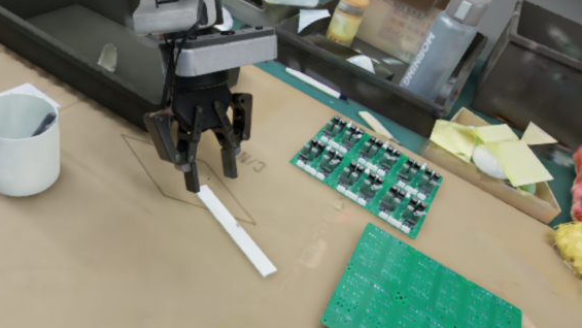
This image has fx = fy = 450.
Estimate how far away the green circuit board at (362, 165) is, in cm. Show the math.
Actual span ~ 20.8 cm
Endpoints: (314, 136), (429, 207)
Span in the image = sqrt((429 - 314)**2 + (207 - 136)**2) = 135 px
Depth = focal length * actual span / span in the image = 450 * 20.8 / 135 = 69.3 cm
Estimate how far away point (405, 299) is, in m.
0.52
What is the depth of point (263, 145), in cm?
70.0
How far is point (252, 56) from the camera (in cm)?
46.6
